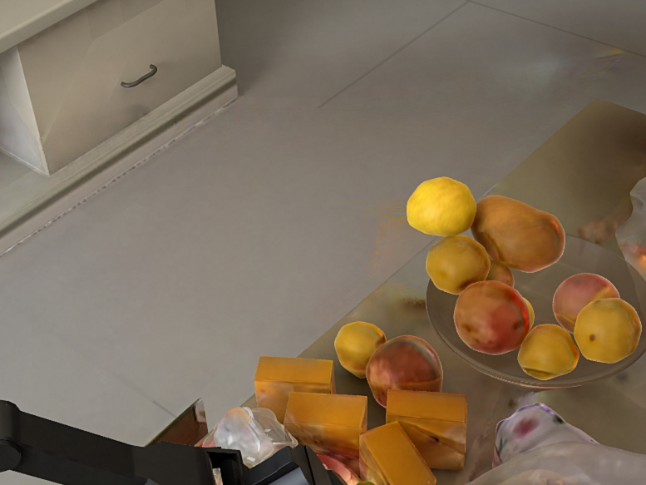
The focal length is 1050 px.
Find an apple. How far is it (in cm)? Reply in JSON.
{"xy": [615, 334], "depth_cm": 118.6}
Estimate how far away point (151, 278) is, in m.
2.243
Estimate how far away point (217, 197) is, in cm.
242.6
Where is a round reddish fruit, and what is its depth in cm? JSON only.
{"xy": [491, 319], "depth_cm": 123.5}
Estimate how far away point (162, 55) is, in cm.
250.6
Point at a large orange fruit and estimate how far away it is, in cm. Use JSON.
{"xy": [531, 230], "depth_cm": 131.8}
